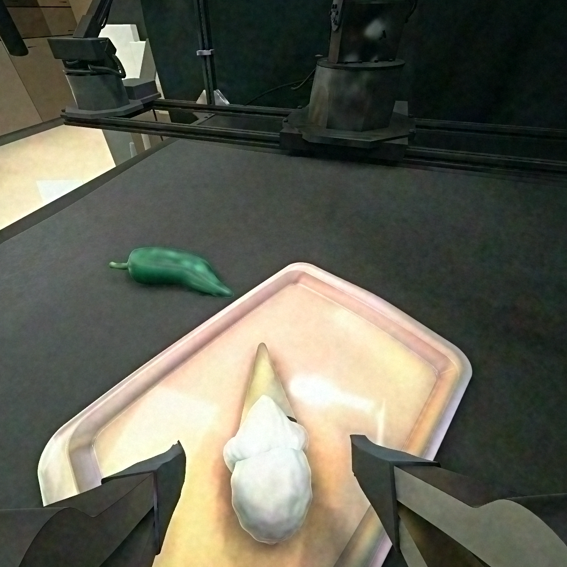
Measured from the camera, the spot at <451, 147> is 0.504 m away.
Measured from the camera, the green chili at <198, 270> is 0.220 m away.
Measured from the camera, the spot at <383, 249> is 0.279 m away.
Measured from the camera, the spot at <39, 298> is 0.210 m away.
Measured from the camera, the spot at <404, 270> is 0.258 m away.
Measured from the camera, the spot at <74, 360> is 0.173 m away.
